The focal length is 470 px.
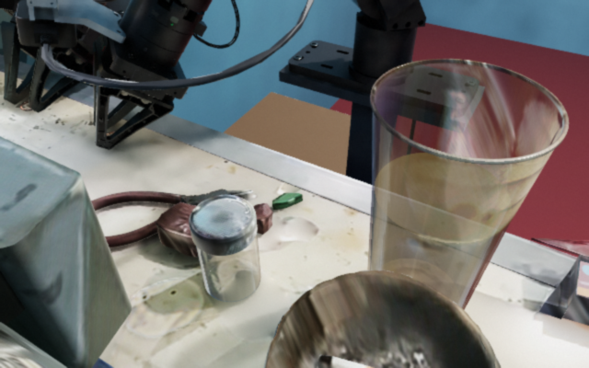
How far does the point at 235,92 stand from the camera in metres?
1.451

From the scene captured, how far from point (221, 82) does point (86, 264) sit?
125.5 centimetres

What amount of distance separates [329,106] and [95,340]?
2.038 meters

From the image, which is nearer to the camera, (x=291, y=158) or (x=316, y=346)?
(x=316, y=346)

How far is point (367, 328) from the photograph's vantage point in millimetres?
233

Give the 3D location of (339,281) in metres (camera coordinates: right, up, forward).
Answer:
(0.022, -0.048, 0.232)

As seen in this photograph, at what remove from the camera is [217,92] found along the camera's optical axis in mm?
1372

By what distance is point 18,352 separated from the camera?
120 mm

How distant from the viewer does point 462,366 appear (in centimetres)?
21.3

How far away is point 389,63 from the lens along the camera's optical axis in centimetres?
47.6

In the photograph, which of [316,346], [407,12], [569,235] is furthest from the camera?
[569,235]

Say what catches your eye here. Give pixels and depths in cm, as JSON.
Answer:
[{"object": "tall translucent cup", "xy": [445, 149], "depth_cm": 28.2}, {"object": "small round lidded container", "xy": [238, 279], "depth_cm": 30.7}, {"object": "green leaf-shaped block", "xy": [284, 199], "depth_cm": 38.9}]

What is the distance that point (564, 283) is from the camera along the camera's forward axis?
1.049 ft

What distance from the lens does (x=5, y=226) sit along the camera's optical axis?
13.9cm

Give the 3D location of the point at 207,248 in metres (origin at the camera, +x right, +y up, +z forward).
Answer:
(-0.053, -0.039, 0.287)

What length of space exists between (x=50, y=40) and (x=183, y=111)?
36.15 inches

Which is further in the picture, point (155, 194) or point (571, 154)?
point (571, 154)

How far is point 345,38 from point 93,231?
2.034m
